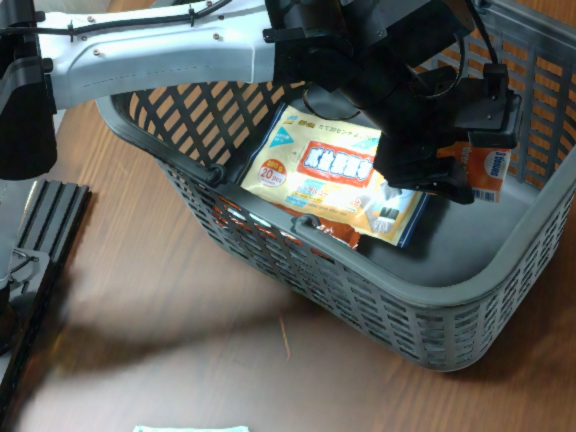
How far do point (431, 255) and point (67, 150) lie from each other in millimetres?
468

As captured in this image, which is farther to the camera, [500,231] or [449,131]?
[500,231]

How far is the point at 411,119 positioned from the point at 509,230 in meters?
0.265

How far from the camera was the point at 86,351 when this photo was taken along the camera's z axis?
49.86 inches

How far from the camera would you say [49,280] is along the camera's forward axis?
4.252 feet

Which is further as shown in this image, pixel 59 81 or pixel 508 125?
pixel 508 125

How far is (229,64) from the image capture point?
0.922 meters

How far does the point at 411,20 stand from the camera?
37.14 inches

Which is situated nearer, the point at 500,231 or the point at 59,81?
the point at 59,81

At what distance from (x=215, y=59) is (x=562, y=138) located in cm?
53.5

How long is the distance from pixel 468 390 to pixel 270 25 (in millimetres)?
461

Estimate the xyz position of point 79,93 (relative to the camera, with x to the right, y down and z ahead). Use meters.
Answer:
(-0.162, -0.095, 0.909)

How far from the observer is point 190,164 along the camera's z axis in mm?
1026

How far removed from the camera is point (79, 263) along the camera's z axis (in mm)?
1324

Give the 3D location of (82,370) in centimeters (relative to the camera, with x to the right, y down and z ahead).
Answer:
(-22.0, 16.6, 125.6)

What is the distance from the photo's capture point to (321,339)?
48.45 inches

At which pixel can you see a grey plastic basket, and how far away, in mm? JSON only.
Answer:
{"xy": [478, 291], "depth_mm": 921}

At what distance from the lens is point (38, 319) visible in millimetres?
1291
